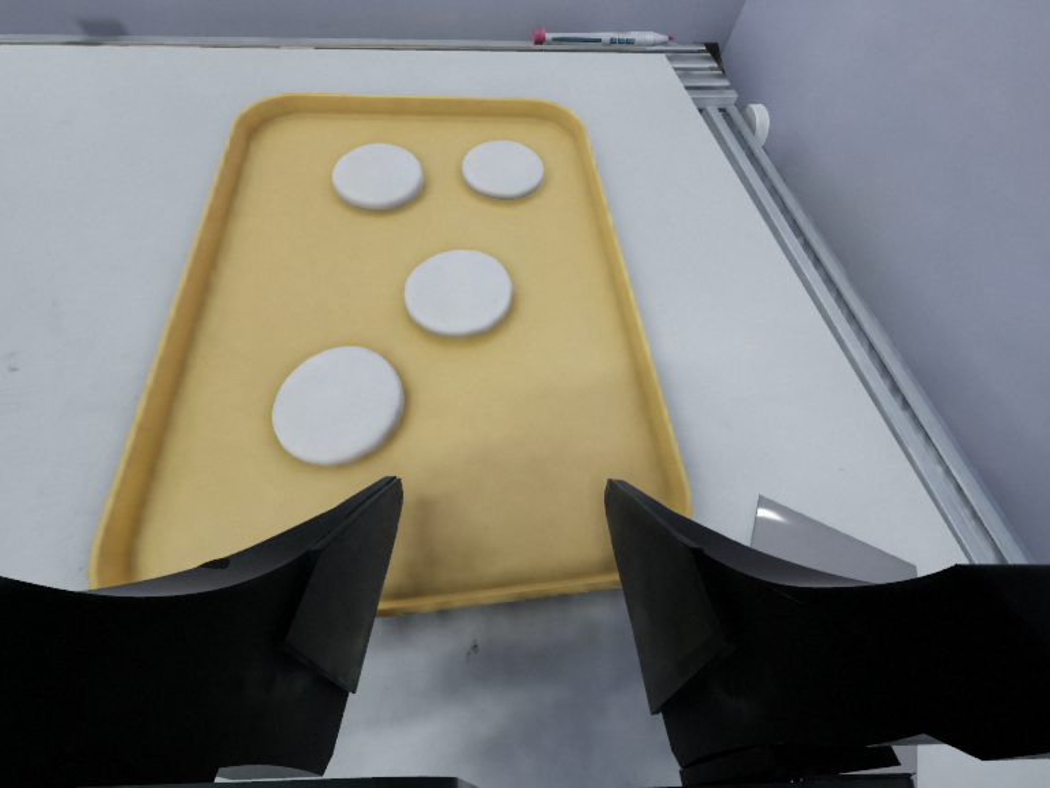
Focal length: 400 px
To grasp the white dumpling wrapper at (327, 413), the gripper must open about 5.5 cm.
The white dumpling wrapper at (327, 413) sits 17.1 cm from the camera.
